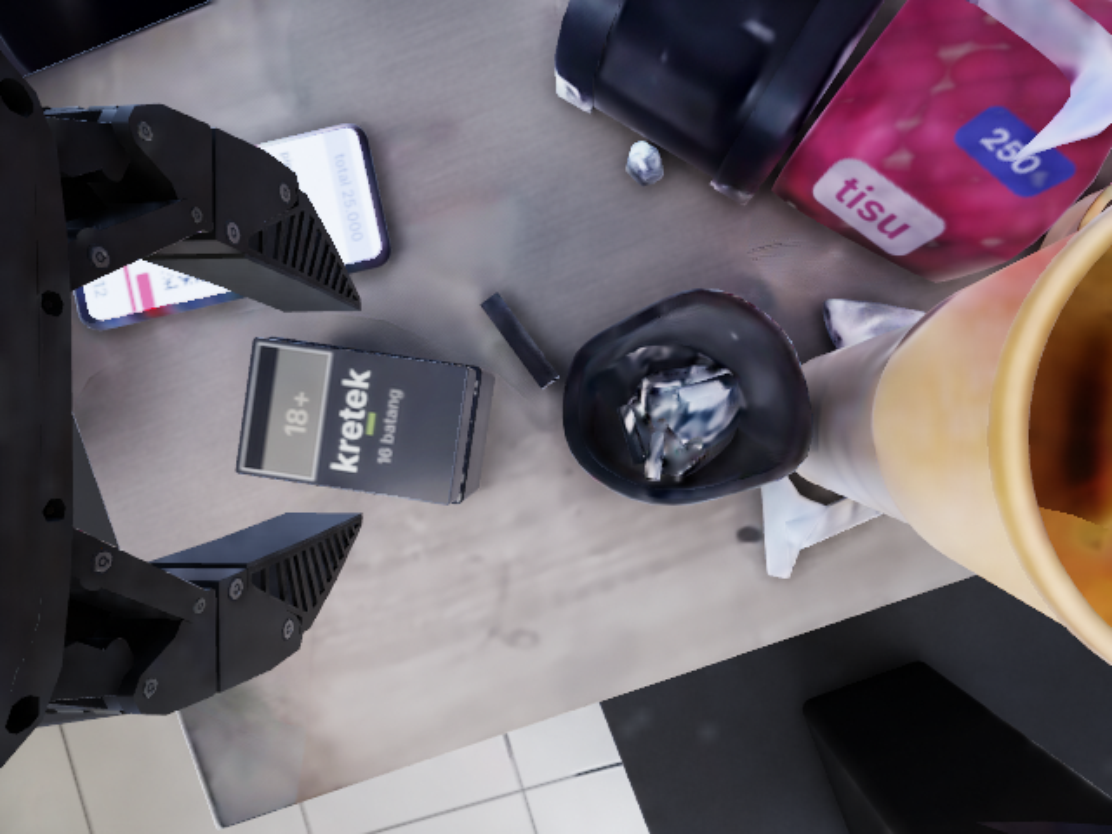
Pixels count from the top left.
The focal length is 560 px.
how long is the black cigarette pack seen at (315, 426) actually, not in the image 9.0 cm
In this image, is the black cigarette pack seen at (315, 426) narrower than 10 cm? yes
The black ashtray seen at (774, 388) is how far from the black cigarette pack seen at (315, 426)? 18.2 cm
